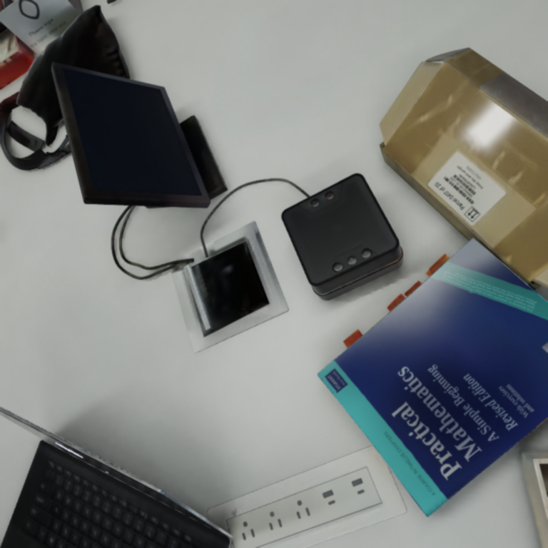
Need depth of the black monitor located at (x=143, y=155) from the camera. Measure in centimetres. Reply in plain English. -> Close to 57.8 cm.
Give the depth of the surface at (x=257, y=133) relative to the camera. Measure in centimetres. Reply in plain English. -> 67.3 cm from the camera.
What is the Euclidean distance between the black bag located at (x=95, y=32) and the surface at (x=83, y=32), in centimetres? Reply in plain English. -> ~2.8 cm
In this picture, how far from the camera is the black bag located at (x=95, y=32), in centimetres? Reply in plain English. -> Somewhere near 80.8 cm.
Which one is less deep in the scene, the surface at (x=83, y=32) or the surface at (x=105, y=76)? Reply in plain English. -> Should be the surface at (x=105, y=76).
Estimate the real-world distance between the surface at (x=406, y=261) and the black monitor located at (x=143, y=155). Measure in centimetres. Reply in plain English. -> It comes to 39.3 cm.
